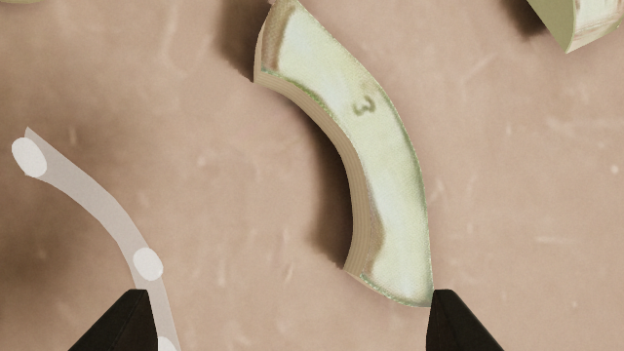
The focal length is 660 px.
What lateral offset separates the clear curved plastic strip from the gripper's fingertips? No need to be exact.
About 6 cm to the left, I think.
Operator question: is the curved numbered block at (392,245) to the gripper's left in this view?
No.
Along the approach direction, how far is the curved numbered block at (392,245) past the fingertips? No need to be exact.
6 cm more.
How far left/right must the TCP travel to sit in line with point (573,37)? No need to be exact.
Probably 8 cm to the right.
